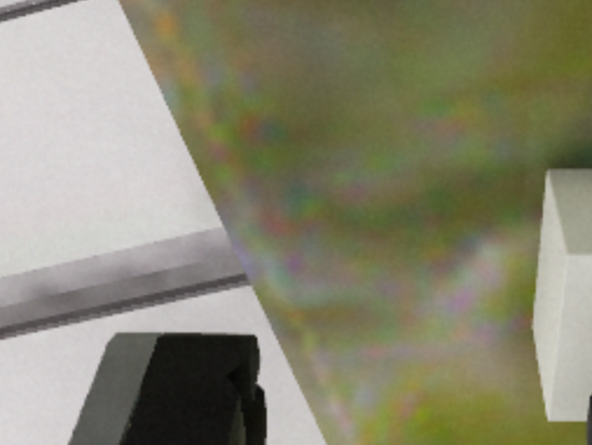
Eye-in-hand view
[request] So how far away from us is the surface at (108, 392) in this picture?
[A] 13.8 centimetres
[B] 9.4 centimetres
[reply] [B]
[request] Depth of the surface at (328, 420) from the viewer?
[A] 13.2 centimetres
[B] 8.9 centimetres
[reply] [A]
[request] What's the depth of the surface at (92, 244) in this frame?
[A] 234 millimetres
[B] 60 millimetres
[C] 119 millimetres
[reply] [C]
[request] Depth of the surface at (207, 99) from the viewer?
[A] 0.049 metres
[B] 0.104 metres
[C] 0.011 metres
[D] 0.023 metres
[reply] [B]
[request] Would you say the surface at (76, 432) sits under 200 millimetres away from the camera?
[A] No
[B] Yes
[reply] [B]
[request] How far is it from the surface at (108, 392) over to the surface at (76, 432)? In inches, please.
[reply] 0.2 inches
